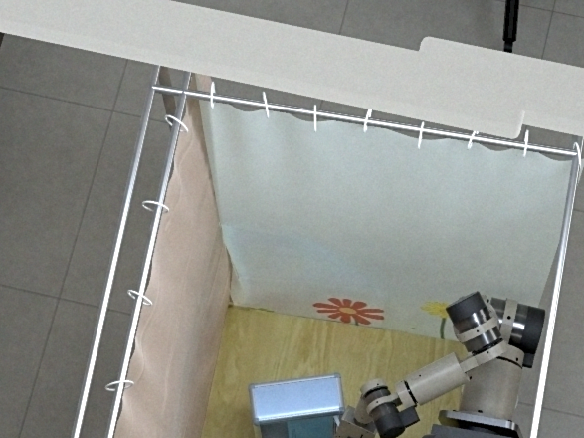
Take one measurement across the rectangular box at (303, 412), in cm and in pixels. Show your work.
Physical span ≈ 21.3 cm
Opposite edges: (251, 419), (345, 407)
Apparent span = √((345 - 251)² + (419 - 407)²) = 95 px
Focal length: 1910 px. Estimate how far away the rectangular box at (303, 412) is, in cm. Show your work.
Depth = focal length · physical span / apparent span = 1910 · 21.3 / 95 = 428.2 cm
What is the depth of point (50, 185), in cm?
563.1
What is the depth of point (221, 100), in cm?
352.5
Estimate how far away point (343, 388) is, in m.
4.637
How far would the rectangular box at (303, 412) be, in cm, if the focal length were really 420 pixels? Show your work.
Depth = focal length · physical span / apparent span = 420 · 21.3 / 95 = 94.2 cm
